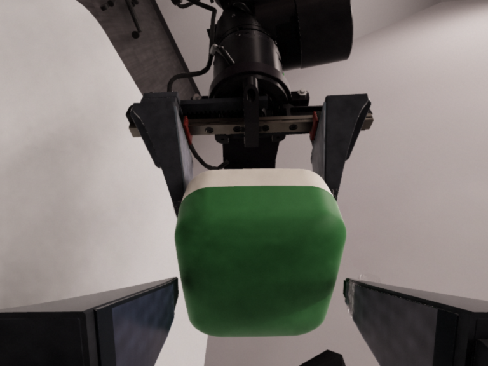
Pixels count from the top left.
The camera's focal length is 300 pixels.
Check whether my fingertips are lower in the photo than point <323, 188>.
yes
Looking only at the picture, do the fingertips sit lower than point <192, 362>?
no
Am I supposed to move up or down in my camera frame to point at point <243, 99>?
up
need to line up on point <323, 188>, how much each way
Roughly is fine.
right by 0.03 metres / up by 0.05 metres
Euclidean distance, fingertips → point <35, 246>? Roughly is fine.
0.17 metres
